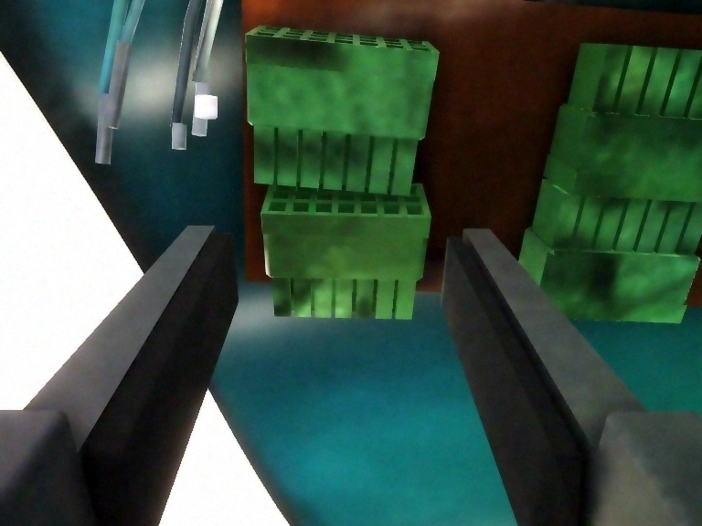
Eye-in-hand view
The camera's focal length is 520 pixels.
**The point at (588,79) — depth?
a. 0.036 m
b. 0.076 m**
b

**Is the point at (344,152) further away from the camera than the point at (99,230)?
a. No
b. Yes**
a

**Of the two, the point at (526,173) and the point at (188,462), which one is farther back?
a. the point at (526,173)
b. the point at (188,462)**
b

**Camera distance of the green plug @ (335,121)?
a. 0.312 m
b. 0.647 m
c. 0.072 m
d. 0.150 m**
c

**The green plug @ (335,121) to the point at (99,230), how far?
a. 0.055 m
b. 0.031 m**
a

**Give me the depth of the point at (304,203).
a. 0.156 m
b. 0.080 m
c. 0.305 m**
b

